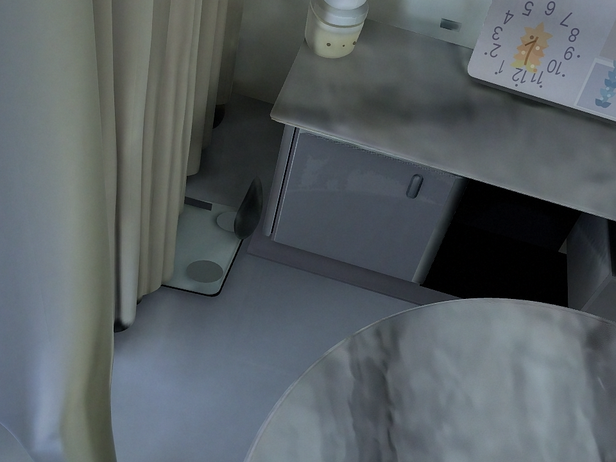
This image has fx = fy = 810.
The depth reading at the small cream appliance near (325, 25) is 4.9 ft.
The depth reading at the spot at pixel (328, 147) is 4.8 ft.
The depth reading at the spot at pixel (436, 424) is 3.6 ft.
